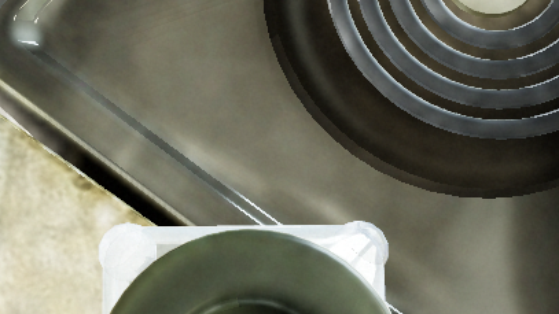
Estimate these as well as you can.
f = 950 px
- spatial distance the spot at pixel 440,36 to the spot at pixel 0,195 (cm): 20.3
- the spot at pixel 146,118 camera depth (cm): 40.1
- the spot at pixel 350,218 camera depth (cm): 40.0
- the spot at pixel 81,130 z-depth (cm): 39.0
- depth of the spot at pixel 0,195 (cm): 41.1
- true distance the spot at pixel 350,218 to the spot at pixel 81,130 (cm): 11.7
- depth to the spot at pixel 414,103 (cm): 38.8
